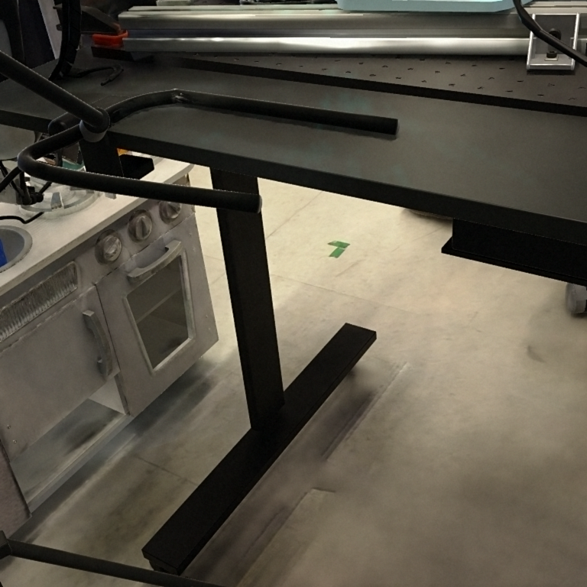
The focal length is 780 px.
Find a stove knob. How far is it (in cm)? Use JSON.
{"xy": [144, 229], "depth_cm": 128.1}
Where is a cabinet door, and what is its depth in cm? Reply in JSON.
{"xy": [59, 380], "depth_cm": 121.4}
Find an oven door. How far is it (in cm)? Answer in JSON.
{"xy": [179, 326], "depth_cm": 145.5}
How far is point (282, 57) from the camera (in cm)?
76.5
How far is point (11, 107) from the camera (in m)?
0.75
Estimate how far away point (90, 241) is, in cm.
120.4
